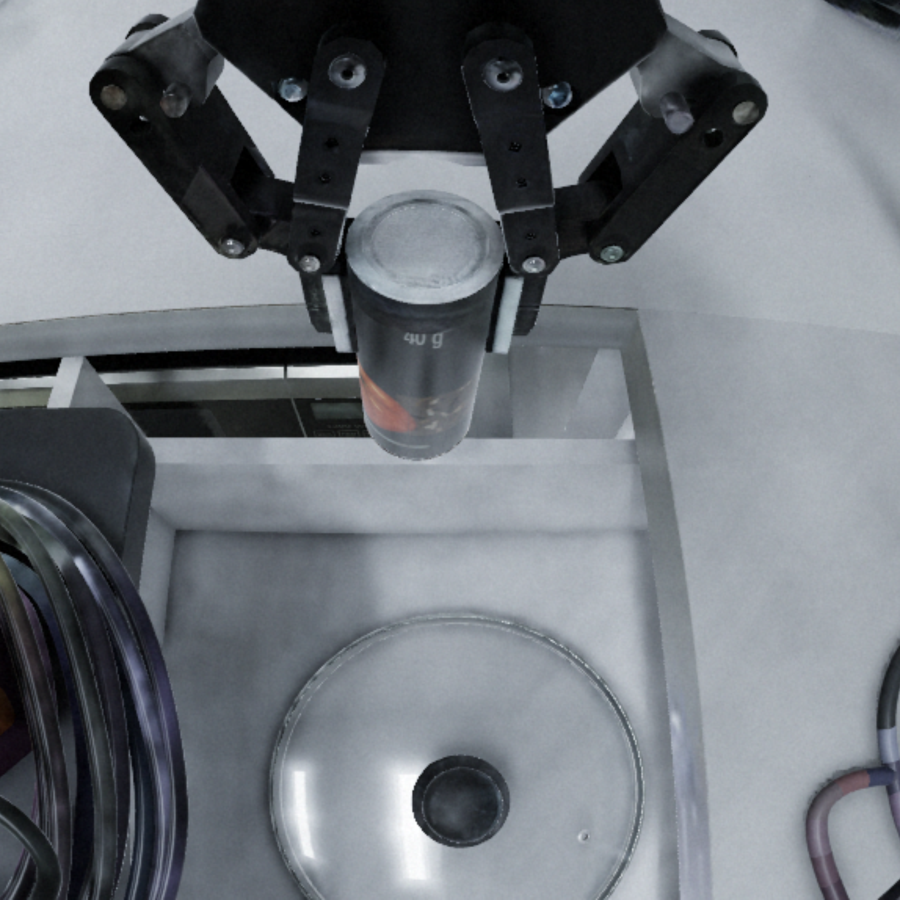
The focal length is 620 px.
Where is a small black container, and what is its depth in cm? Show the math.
Pixel: (428, 384)
Edge pixels: (359, 375), (482, 361)
Span in the image = √((482 - 359)² + (375 - 361)²) = 124 px
True span ≈ 3.8 cm
Depth = focal length × true span / span in the image = 620 × 3.8 / 124 = 19.0 cm
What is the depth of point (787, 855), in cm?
19.3
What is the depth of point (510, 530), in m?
0.44
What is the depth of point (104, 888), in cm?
12.5
